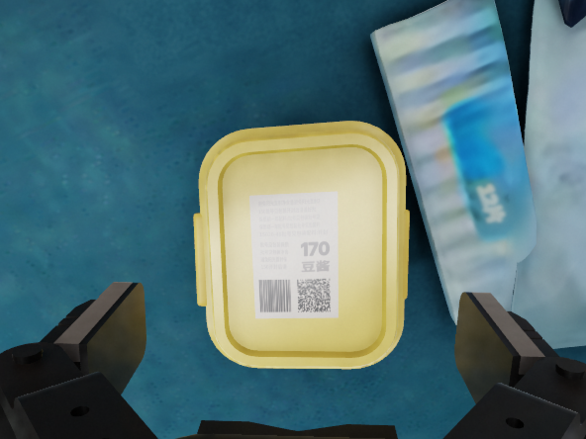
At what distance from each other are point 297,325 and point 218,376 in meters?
0.089

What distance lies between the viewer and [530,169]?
23.2 centimetres

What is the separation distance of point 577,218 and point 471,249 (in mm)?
48

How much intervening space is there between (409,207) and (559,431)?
0.595 ft

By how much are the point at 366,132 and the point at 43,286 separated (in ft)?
0.587

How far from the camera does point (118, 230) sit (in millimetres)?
256

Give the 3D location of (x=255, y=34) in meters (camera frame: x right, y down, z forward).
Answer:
(-0.016, -0.081, 0.232)

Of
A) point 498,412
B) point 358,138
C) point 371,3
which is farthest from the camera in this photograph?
point 371,3

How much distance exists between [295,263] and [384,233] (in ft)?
0.114

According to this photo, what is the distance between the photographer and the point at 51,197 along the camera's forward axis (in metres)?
0.252

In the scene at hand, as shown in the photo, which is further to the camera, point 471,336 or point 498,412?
point 471,336

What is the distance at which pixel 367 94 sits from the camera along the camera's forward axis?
237 millimetres

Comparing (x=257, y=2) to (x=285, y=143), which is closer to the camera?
(x=285, y=143)

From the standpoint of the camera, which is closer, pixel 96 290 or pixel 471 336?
pixel 471 336

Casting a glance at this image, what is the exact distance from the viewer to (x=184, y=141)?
0.802ft

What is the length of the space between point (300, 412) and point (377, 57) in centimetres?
18.1

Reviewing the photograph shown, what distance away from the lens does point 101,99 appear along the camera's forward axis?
24.1 cm

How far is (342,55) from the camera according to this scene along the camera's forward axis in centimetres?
23.3

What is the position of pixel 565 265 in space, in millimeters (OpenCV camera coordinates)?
(123, 21, 237)

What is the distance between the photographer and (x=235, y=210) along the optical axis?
19.4cm

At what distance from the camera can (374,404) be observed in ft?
0.907

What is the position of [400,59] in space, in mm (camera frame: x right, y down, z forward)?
(45, -66, 219)

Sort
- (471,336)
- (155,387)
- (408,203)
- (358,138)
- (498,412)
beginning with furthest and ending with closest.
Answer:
(155,387) > (408,203) > (358,138) > (471,336) > (498,412)
